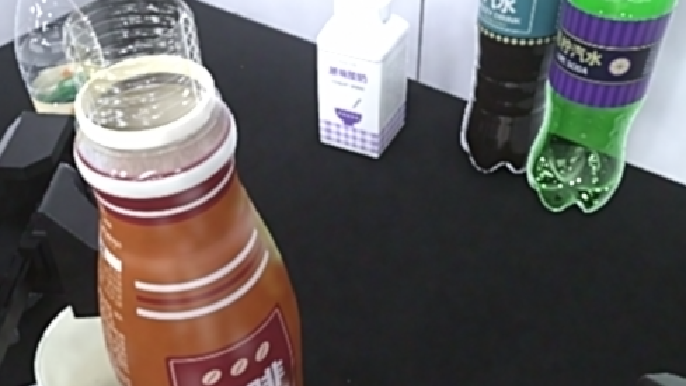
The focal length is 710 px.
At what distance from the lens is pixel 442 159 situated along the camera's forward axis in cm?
58.3

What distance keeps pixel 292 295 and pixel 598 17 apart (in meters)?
0.304

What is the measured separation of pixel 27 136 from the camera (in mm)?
257

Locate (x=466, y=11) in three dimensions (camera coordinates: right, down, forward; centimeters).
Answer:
(10.0, -14.8, 59.9)

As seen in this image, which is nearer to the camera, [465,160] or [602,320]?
[602,320]

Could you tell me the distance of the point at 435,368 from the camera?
0.431 meters

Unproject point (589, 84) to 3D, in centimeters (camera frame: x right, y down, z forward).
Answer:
(15.1, -6.6, 45.5)

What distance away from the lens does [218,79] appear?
68.4 centimetres

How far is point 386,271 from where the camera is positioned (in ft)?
1.611

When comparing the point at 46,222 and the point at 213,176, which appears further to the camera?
the point at 46,222

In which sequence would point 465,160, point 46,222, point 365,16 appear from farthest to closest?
point 465,160
point 365,16
point 46,222

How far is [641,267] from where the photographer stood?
49.1 centimetres

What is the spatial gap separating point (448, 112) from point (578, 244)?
0.178 meters

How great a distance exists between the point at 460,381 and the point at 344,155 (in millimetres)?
230

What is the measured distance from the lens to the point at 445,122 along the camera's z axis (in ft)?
2.035

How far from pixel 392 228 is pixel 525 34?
0.523 feet

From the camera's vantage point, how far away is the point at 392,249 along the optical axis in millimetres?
507
